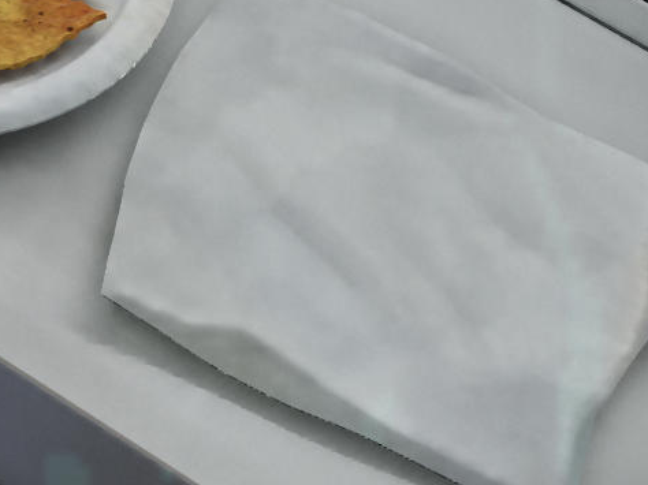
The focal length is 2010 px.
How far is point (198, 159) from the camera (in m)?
0.47
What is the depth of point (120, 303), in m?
0.44
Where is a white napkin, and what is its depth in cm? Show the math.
Position in the image: (391, 197)
Opposite edges: (142, 127), (638, 353)
Span in pixels = √((638 - 142)² + (353 - 127)²) = 545 px
Actual span ≈ 12.7 cm
Depth = focal length · actual span / span in pixels = 2010 · 12.7 / 545 = 46.8 cm
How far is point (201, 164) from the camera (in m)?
0.47
